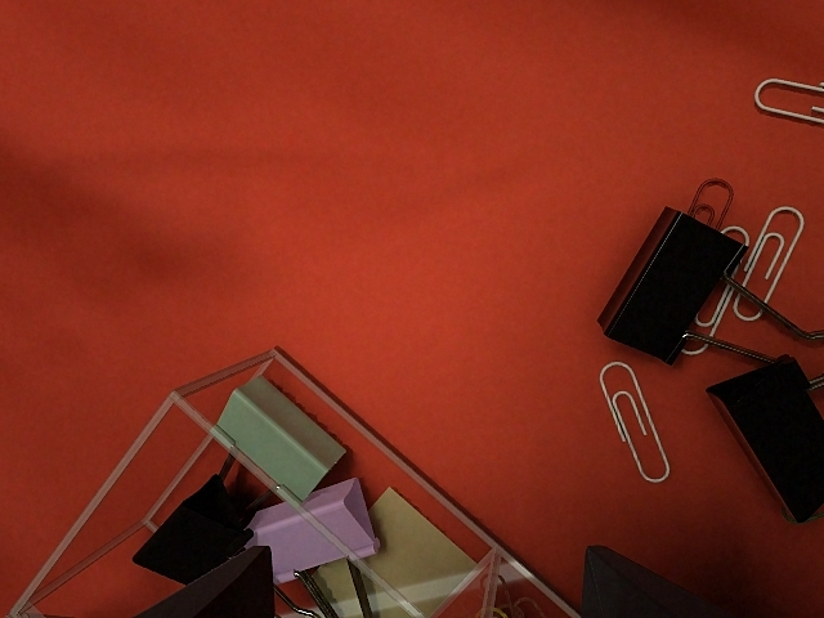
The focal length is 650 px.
How far the fingers are from the black binder clip at (780,451)? Tell me briefly.
Answer:
Looks like 87 millimetres.
What advance is still needed to bring the fingertips level with the point at (509,242)? Answer in a sentence.
Answer:
I'd say 72 millimetres.
Which is closer, the point at (214,260) or the point at (501,343), to the gripper fingertips? Answer in a sentence.
Answer:
The point at (501,343) is nearer.
sideways move needed to align with the point at (509,242)? Tell me briefly.
Answer:
Maybe 22 millimetres to the right.
